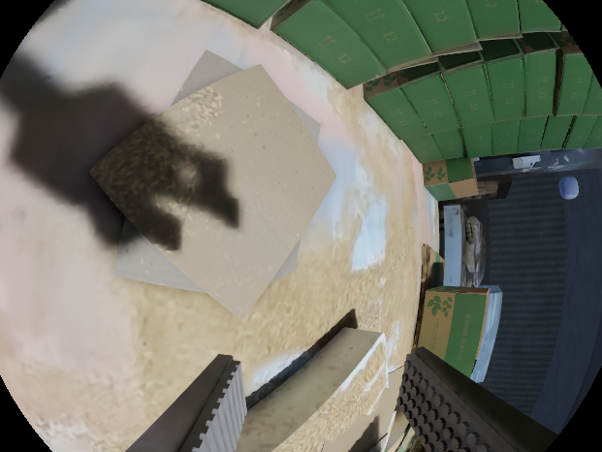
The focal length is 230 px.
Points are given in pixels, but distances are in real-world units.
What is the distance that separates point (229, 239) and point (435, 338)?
24.97 inches

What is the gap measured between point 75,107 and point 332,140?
31.9 cm

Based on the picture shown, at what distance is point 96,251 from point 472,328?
2.408 feet

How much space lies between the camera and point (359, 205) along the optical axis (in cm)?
36.7

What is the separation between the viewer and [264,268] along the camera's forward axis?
214 mm

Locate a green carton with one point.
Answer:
(395, 34)

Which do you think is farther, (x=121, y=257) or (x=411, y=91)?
(x=411, y=91)

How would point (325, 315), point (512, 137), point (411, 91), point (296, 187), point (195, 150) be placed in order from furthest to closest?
point (512, 137), point (411, 91), point (325, 315), point (296, 187), point (195, 150)

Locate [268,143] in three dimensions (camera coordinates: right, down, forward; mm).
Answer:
(-34, -85, 223)

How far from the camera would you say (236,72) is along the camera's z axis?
204mm

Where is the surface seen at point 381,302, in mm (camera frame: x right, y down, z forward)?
(157, 148, 412)

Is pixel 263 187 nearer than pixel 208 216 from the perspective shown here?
No

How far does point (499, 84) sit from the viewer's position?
261 mm

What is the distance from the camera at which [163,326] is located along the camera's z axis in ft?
0.488

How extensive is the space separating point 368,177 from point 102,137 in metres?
0.395

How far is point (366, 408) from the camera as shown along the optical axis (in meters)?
0.251

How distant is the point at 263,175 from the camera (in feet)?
0.707

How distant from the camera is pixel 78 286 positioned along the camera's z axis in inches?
4.09
